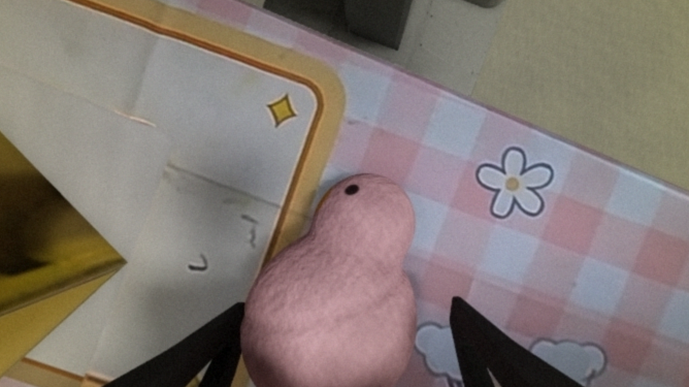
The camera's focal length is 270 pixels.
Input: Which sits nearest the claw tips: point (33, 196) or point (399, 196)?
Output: point (399, 196)
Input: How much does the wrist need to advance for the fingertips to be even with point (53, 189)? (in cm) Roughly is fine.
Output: 4 cm
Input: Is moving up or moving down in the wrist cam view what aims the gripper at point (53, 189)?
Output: up
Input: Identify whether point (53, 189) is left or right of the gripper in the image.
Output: left
